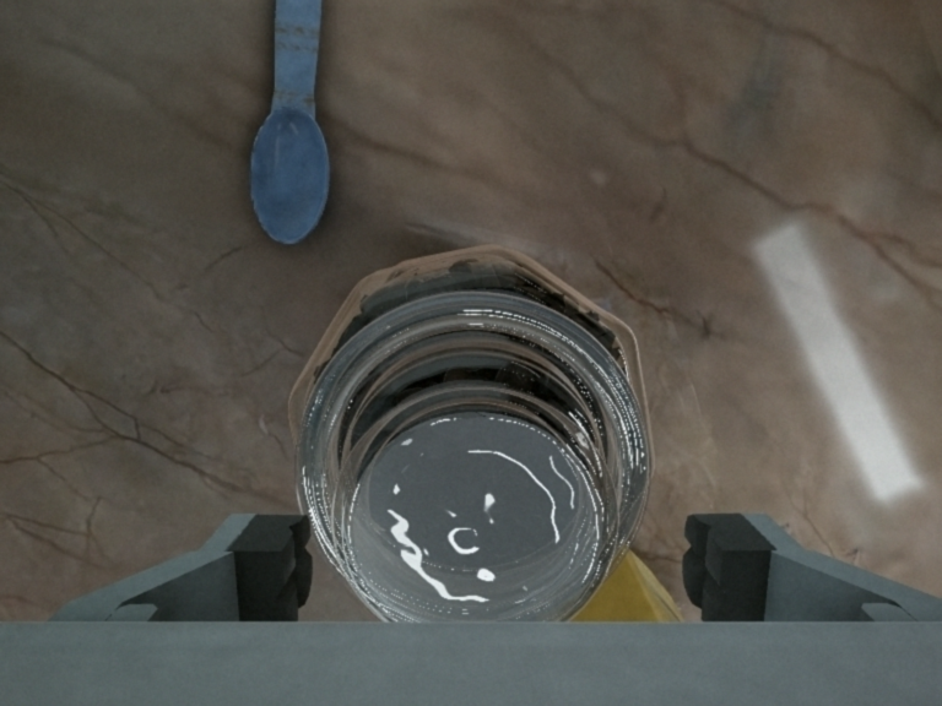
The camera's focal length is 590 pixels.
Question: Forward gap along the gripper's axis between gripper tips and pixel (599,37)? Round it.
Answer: 18 centimetres

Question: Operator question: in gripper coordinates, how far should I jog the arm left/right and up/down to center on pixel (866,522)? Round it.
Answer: right: 20 centimetres / down: 9 centimetres

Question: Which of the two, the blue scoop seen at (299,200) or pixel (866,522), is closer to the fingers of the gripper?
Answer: the blue scoop seen at (299,200)

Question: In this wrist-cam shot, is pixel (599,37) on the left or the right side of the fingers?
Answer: right

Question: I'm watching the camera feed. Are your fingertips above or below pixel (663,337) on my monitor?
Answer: below

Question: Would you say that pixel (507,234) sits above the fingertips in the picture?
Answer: yes

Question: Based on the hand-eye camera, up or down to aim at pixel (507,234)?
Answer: up

